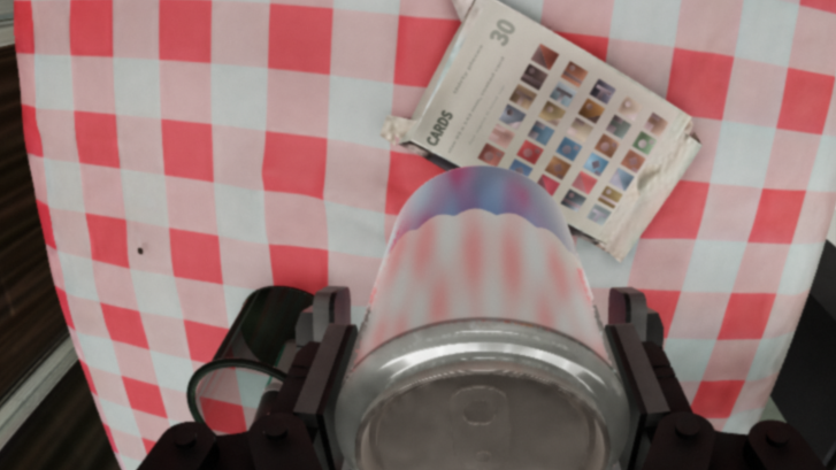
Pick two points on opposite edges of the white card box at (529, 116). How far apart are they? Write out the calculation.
Actual size ≈ 16.1 cm
Edges: (436, 67), (671, 191)
Apparent size = √((671 − 436)² + (191 − 67)²) = 266 px
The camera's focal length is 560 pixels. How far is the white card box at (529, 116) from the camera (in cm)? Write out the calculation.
Distance = focal length × actual size / apparent size = 560 × 16.1 / 266 = 33.9 cm
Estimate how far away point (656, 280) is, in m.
0.359
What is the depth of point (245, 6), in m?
0.310
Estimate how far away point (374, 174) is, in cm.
33.7
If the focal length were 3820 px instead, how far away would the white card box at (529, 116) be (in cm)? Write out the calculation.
Distance = focal length × actual size / apparent size = 3820 × 16.1 / 266 = 231.2 cm
